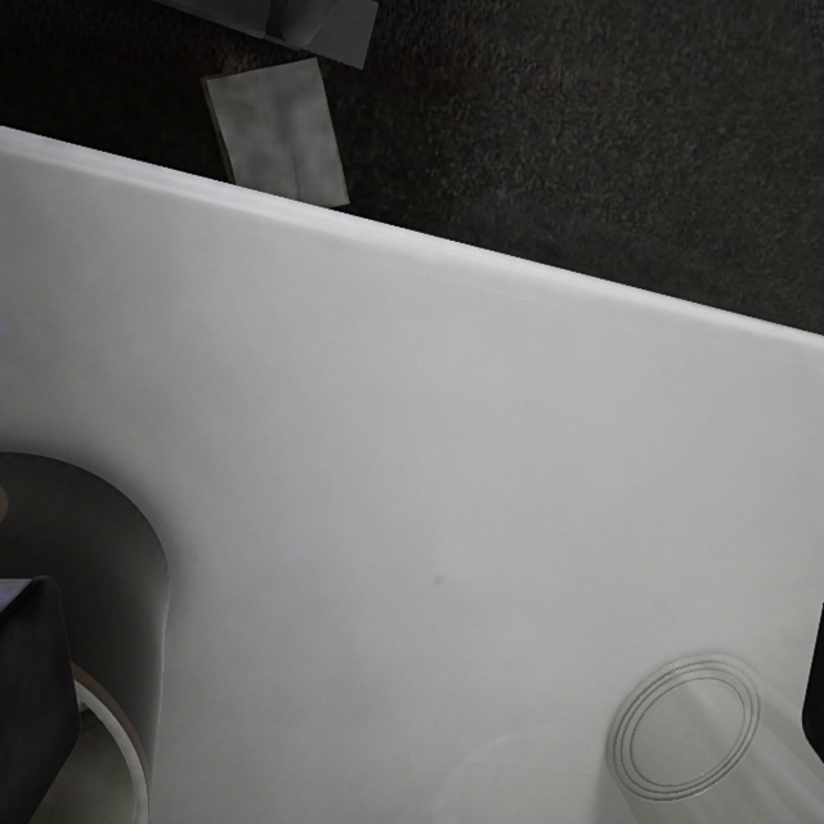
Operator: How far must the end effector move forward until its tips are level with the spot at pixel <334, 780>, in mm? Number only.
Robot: 133
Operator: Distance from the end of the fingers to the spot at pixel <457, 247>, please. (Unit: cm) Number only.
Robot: 15
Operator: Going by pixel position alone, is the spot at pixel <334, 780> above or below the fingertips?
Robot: below
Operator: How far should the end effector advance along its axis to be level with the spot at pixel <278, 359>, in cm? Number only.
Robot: 13
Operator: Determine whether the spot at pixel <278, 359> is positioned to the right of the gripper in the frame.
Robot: nope
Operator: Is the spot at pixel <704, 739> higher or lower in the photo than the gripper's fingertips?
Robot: lower
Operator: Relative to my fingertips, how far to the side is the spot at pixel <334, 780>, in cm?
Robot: 3 left
